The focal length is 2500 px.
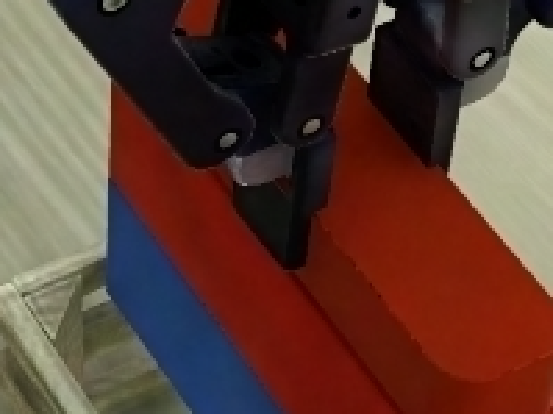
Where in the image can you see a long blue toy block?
(131, 245)

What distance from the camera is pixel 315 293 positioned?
1.555 ft

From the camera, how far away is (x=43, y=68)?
0.716 m

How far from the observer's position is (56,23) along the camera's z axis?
72.9 centimetres

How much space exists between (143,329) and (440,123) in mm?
121

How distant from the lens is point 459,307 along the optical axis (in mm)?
449

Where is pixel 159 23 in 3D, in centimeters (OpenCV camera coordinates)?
(-1.9, -2.9, 39.8)

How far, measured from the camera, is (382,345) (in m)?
0.455

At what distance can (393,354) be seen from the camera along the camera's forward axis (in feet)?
1.484

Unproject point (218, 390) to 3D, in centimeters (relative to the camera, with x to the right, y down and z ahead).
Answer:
(-1.2, 3.9, 53.1)

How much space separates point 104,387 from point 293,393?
0.431ft

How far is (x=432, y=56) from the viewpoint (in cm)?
45.8

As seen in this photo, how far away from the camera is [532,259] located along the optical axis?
674 mm
